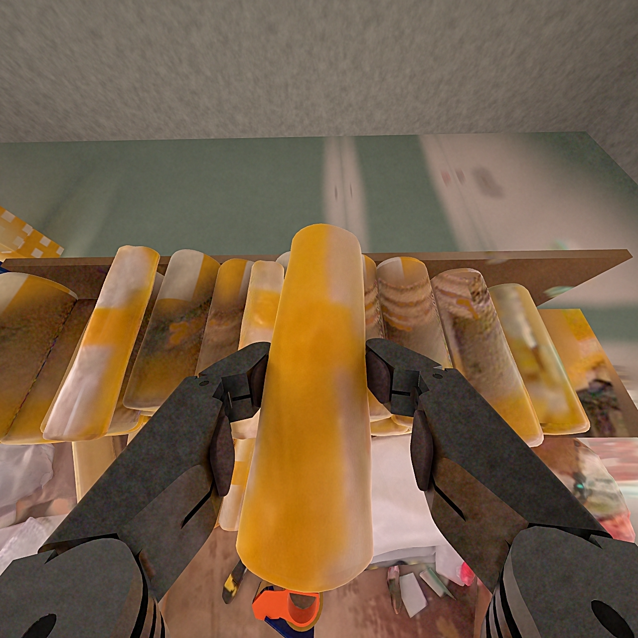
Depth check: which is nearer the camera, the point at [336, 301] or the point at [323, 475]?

the point at [323, 475]

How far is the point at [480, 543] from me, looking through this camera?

~0.067 m

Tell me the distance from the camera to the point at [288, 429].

~0.114 m

